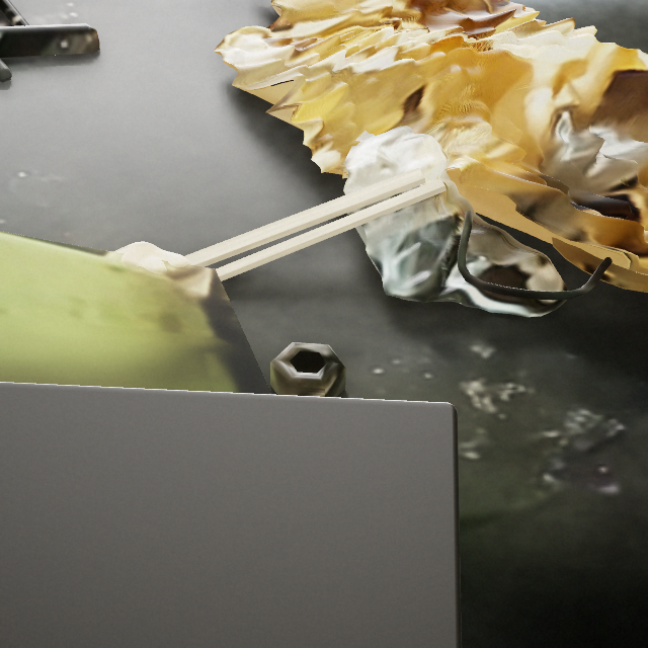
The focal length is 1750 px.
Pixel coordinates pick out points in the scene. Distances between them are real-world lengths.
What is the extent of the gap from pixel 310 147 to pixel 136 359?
9.98 inches

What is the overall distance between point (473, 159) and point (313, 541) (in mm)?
504

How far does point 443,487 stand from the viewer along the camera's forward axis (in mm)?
802

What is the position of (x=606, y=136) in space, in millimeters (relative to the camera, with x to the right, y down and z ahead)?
(206, -137, 1276)

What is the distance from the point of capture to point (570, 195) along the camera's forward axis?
1235 millimetres

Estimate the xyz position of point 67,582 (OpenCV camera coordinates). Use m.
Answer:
(-0.111, 0.111, 0.755)

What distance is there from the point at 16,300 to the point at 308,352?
0.193 meters

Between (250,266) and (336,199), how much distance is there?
78 millimetres

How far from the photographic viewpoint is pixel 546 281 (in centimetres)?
119.4

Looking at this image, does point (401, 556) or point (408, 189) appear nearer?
point (401, 556)

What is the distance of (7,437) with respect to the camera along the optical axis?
820 millimetres

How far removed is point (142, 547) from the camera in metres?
0.771

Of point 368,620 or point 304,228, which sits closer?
point 368,620

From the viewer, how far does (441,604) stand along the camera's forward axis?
29.55 inches

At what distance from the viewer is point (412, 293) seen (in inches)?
46.04

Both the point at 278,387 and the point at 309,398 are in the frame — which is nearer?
the point at 309,398

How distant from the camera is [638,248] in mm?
1175
